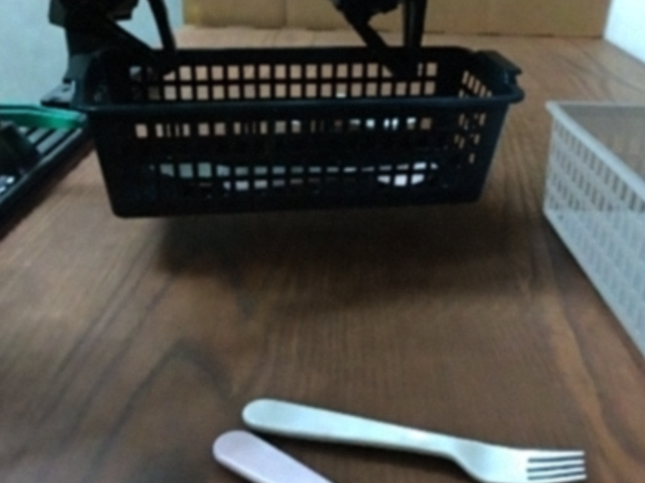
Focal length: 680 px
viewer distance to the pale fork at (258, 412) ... 13.3 in
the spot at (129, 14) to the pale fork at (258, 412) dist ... 23.7 in
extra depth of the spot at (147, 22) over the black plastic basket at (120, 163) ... 35.9 in
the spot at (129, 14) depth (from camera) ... 31.2 in
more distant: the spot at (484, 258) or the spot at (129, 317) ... the spot at (484, 258)
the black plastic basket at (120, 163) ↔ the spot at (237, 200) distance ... 3.2 in
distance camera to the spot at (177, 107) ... 16.3 in
